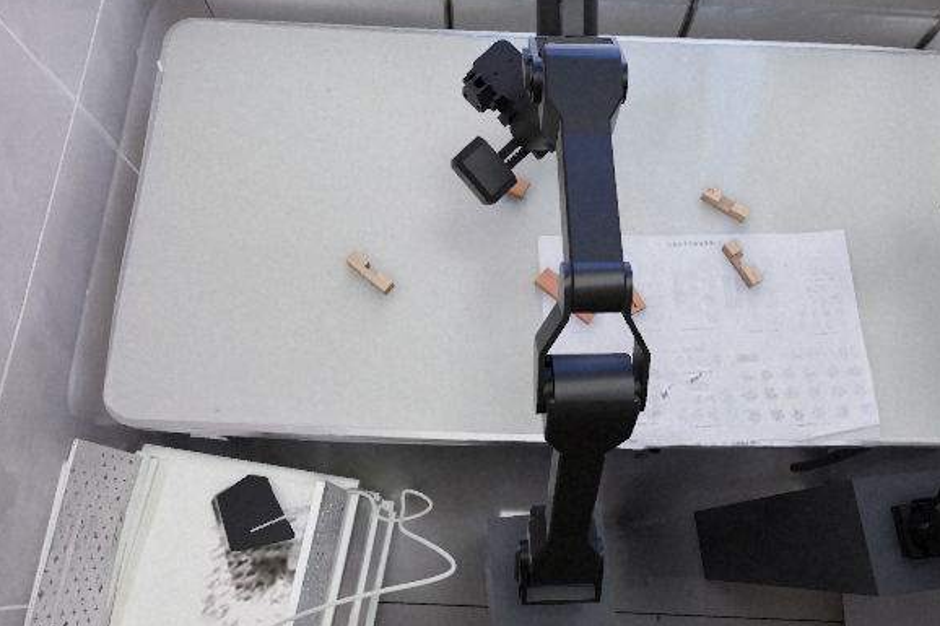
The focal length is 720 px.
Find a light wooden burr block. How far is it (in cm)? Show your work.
Pixel: (737, 210)
Opposite edges: (704, 191), (747, 216)
Size in pixels = sqrt((747 - 704)^2 + (216 - 191)^2) = 50 px
Real size ≈ 6.7 cm
Depth = focal length * real size / size in pixels = 720 * 6.7 / 50 = 96.5 cm
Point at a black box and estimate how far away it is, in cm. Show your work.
Pixel: (233, 503)
Opposite edges: (245, 476), (263, 546)
Size in pixels = sqrt((263 - 245)^2 + (546 - 476)^2) = 72 px
Real size ≈ 10.6 cm
Depth = focal length * real size / size in pixels = 720 * 10.6 / 72 = 106.0 cm
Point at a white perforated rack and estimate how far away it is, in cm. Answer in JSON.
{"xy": [181, 608], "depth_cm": 102.7}
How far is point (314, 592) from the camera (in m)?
0.95
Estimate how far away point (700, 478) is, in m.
1.58
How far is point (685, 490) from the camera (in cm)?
157.5
